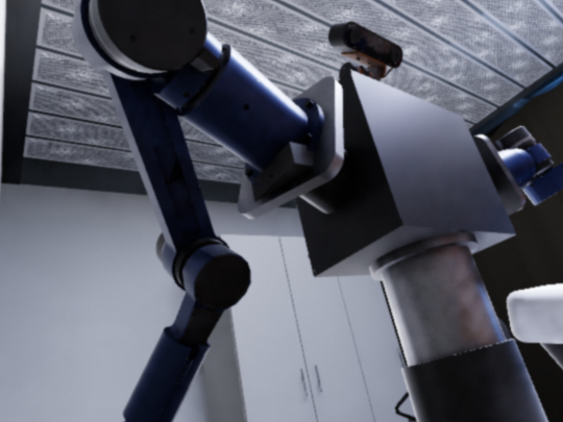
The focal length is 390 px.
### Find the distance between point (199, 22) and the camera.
34.7 cm.

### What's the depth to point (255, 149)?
44.9 cm.

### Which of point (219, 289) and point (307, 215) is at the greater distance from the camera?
Point (307, 215).

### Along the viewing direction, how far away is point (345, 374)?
228.9 cm.

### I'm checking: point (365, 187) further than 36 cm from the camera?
Yep.

